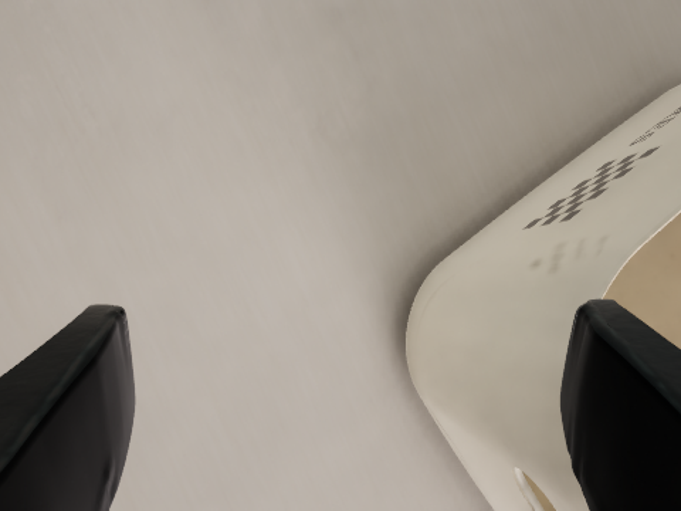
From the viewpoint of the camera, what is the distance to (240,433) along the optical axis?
0.323 m

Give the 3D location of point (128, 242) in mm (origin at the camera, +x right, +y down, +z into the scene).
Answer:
(-84, -5, 310)

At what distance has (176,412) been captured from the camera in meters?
0.316

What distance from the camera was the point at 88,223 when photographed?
1.004ft

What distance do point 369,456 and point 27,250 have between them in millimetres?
163

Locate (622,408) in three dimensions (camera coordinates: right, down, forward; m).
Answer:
(0.036, 0.020, 0.103)

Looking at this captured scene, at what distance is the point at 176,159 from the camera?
0.316 metres

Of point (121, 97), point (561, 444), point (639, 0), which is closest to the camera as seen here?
point (561, 444)

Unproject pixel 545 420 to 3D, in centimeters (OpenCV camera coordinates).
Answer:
(5.4, 4.3, 21.0)

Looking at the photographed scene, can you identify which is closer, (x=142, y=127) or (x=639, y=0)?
(x=142, y=127)

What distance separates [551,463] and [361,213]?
0.505 feet

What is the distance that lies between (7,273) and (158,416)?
8.0 centimetres

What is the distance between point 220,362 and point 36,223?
0.090m

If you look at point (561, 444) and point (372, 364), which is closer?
point (561, 444)

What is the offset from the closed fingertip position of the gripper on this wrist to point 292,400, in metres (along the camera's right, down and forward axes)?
(-0.021, 0.045, 0.205)

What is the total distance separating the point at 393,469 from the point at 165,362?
10.9cm

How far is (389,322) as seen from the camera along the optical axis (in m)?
0.342

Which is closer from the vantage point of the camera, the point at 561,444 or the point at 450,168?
the point at 561,444

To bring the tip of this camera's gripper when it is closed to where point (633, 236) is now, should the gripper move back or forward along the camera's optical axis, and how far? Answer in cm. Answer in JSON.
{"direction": "forward", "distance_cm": 8.6}

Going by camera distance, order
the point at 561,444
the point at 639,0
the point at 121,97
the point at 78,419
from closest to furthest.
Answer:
the point at 78,419 → the point at 561,444 → the point at 121,97 → the point at 639,0

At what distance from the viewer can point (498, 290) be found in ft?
0.850

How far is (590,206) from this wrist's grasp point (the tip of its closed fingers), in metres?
0.164

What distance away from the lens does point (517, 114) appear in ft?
1.182

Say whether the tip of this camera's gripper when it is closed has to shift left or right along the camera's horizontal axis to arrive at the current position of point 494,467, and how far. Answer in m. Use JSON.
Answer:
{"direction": "right", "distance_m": 0.051}

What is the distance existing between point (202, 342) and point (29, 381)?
225 millimetres

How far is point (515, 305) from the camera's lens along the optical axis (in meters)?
0.241

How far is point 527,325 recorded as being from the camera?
229mm
